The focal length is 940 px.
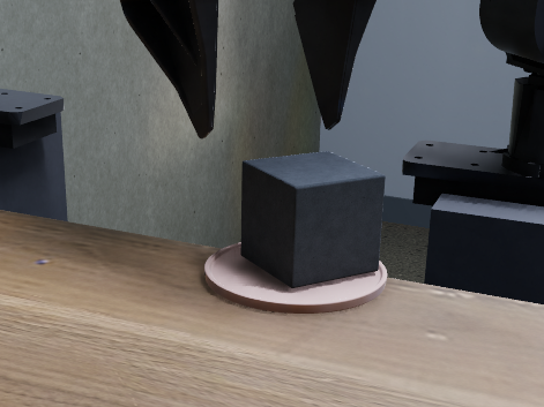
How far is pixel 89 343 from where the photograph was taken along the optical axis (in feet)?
1.351

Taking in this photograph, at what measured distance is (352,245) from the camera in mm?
471

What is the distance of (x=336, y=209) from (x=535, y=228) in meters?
0.192

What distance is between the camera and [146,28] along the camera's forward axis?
0.482 metres

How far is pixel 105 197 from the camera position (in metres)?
2.045

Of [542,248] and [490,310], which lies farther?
[542,248]

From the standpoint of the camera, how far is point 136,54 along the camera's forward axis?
2087 millimetres

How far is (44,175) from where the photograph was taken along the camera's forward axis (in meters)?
0.843

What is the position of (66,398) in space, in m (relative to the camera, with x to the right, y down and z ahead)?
(-0.079, 0.076, 0.365)

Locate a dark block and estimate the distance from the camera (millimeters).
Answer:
(300, 197), 447 millimeters

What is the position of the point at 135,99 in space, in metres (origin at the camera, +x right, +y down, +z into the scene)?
(-0.294, -0.223, 2.107)

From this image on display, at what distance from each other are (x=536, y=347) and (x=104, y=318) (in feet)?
0.650

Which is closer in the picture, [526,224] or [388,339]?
[388,339]

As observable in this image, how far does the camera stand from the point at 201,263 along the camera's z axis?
50.5 centimetres

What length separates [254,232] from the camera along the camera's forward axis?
0.484 meters

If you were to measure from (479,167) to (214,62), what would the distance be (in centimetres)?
25.3

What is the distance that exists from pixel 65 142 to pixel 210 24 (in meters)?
1.482
